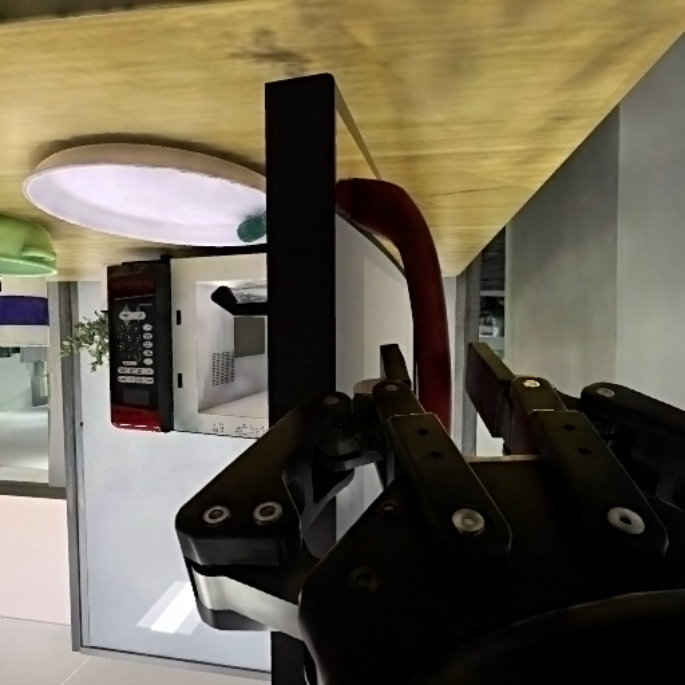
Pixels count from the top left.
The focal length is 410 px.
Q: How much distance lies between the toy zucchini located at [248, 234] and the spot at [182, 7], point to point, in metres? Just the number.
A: 0.290
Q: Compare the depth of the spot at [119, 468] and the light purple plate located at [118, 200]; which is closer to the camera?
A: light purple plate located at [118, 200]
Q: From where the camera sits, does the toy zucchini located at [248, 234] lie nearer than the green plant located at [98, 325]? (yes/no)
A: Yes
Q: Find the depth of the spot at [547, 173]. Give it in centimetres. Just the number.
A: 35.4
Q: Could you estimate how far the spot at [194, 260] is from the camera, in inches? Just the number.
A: 24.9
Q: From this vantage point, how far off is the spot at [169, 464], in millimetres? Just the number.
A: 1078
